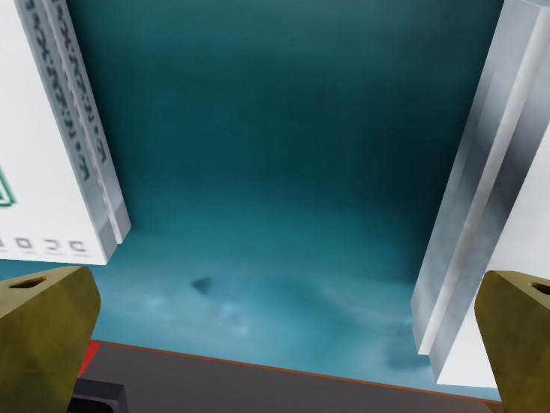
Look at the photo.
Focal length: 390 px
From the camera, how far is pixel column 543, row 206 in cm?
10.1
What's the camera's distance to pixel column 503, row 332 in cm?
8.4
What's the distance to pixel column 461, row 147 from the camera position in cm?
13.3
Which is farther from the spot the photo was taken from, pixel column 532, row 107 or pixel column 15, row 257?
pixel column 15, row 257
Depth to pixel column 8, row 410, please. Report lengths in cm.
7.1
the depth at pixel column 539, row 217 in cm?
10.3
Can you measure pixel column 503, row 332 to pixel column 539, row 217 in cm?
3.7
